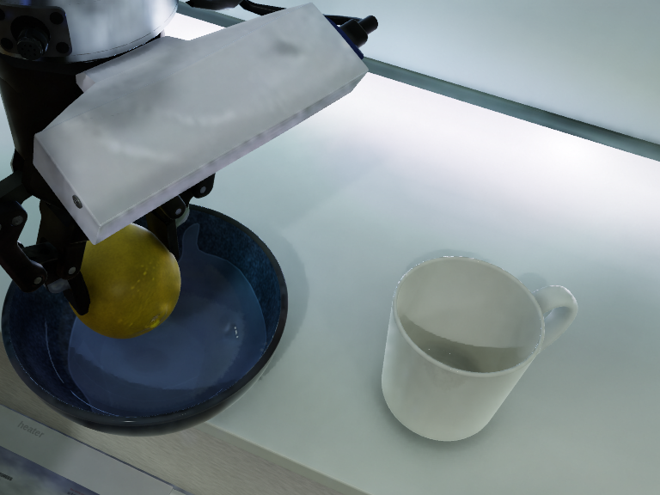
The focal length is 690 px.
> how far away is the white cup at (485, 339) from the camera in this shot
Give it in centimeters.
48.2
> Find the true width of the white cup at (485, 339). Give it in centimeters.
9.1
